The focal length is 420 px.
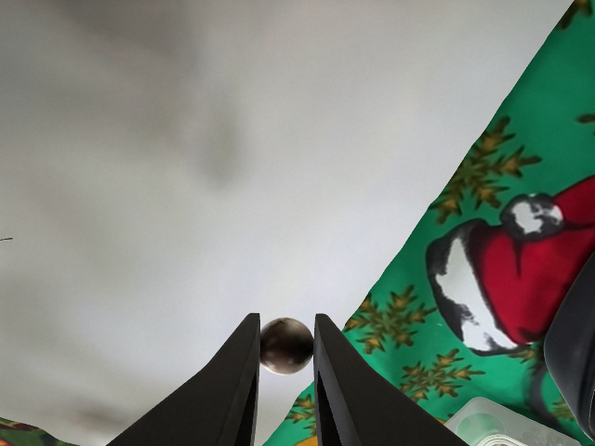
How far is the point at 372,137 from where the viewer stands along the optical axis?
0.148m

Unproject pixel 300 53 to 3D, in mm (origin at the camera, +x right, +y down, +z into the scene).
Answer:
(1, -54, 133)

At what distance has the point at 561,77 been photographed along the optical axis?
143 millimetres

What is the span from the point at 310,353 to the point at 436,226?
3.23 inches

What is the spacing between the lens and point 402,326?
0.195 metres

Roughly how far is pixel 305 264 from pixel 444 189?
64 millimetres

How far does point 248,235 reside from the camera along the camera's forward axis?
0.552 ft

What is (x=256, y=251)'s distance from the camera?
173 millimetres

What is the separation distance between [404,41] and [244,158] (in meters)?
0.066

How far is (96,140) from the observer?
146 millimetres

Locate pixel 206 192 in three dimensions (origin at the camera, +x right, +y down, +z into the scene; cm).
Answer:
(-3.4, -1.1, 15.7)

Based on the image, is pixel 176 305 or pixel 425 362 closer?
pixel 176 305

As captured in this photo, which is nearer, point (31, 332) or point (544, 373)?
point (31, 332)

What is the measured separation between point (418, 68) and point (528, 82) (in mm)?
41

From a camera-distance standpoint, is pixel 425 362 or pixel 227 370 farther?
pixel 425 362

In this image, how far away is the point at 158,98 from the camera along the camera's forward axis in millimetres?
140

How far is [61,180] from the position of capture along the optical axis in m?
0.154
